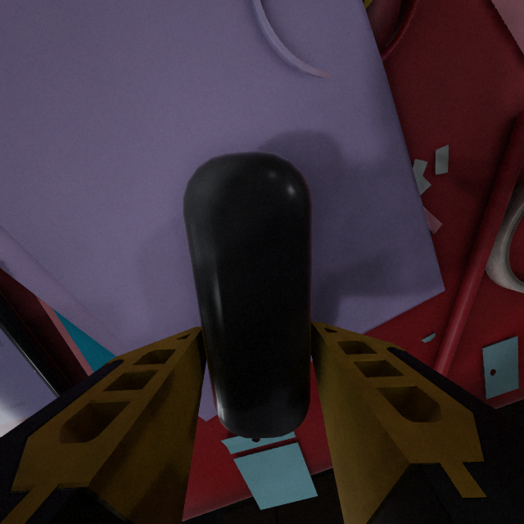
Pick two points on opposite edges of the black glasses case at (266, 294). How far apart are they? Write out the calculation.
Physical size ≈ 4.5 cm
Edges: (195, 294), (311, 294)
Apparent size = 311 - 195 = 116 px
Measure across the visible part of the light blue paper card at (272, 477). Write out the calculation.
Physical size ≈ 6.3 cm
Edges: (247, 484), (307, 468)
Apparent size = √((307 - 247)² + (484 - 468)²) = 62 px
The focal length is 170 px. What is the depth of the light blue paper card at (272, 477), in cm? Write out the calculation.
Distance = focal length · physical size / apparent size = 170 · 6.3 / 62 = 17.3 cm
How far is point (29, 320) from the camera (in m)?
0.121
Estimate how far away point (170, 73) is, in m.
0.083
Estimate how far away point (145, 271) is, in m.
0.108
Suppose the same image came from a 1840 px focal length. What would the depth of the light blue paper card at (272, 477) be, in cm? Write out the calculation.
Distance = focal length · physical size / apparent size = 1840 · 6.3 / 62 = 187.0 cm
